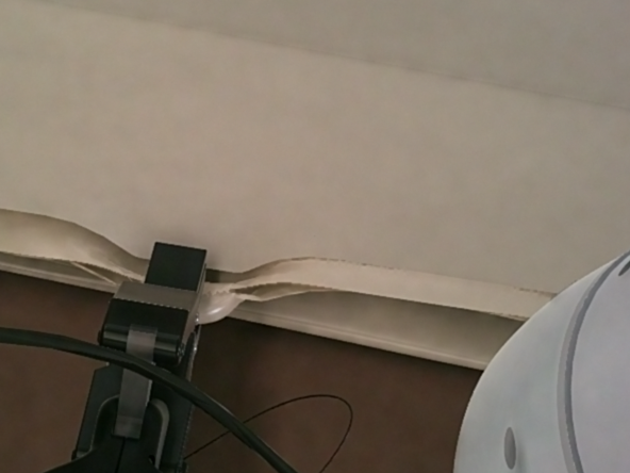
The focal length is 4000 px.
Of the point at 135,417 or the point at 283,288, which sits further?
the point at 283,288

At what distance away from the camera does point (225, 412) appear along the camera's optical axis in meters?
1.258

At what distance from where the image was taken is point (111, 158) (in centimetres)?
147.0

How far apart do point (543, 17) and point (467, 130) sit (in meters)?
0.059

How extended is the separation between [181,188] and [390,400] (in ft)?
0.372

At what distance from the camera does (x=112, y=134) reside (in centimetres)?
147.7

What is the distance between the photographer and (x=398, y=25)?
4.984ft

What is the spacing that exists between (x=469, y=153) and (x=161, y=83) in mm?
118

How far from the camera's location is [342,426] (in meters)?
1.489

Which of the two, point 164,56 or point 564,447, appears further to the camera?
point 164,56

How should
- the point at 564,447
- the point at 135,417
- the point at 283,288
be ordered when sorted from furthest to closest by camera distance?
the point at 283,288, the point at 135,417, the point at 564,447

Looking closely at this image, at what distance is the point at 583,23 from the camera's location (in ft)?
4.997

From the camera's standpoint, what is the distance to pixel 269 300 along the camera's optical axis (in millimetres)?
1485

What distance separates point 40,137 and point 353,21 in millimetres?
132

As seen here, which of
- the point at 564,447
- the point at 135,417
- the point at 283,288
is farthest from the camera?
the point at 283,288

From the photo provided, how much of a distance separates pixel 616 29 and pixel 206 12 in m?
0.156

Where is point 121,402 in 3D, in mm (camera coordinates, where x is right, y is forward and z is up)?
(-64, 1325, -55)

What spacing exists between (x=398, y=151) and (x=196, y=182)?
7.8cm

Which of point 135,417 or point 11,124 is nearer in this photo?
point 135,417

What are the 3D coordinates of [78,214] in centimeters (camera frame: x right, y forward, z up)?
(-8.6, 145.2, 0.8)

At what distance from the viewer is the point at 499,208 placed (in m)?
1.473

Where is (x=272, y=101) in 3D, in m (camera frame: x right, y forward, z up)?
(-0.016, 1.495, 0.050)

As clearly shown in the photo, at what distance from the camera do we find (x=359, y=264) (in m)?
1.450
